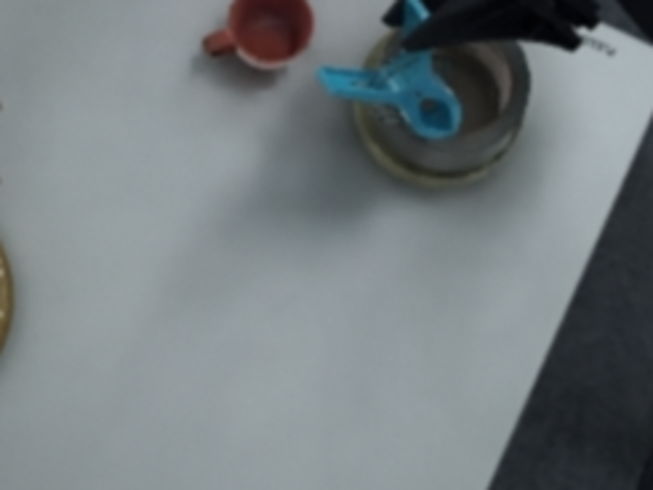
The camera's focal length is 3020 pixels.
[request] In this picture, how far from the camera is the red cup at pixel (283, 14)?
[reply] 2.08 m.
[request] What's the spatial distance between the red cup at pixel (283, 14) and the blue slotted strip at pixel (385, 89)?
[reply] 0.20 m.
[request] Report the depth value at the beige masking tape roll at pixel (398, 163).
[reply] 2.04 m.
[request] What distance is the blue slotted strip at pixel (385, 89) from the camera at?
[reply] 1.90 m.
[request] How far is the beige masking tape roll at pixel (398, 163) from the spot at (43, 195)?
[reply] 0.24 m.
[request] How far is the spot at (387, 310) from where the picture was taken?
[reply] 2.05 m.
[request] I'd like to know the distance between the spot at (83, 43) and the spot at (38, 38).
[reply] 0.03 m.
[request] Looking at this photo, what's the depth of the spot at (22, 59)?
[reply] 2.06 m.
